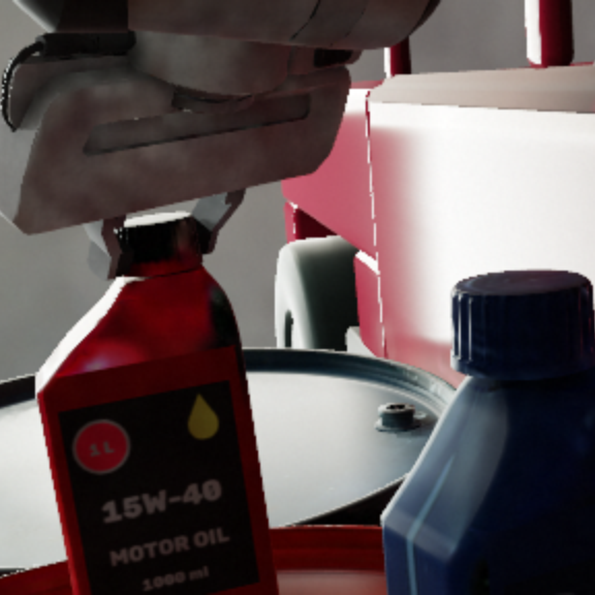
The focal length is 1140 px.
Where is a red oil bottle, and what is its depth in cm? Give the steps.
Location: (176, 505)
Edges: (47, 459), (254, 427)
Size in pixels = √((254 - 47)² + (459 - 427)²) = 209 px
Real size ≈ 10.7 cm
Distance from the camera = focal length × real size / size in pixels = 1140 × 10.7 / 209 = 58.4 cm
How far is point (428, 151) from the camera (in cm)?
162.1
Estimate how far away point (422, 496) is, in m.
0.37
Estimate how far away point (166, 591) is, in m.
0.61
